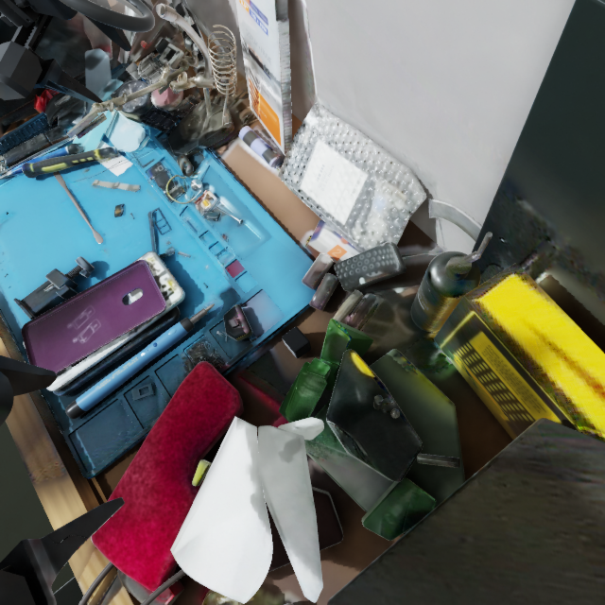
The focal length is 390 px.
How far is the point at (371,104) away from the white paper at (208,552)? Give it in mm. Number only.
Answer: 364
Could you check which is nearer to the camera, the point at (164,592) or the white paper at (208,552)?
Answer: white paper at (208,552)
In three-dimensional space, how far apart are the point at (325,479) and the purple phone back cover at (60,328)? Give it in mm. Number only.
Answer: 310
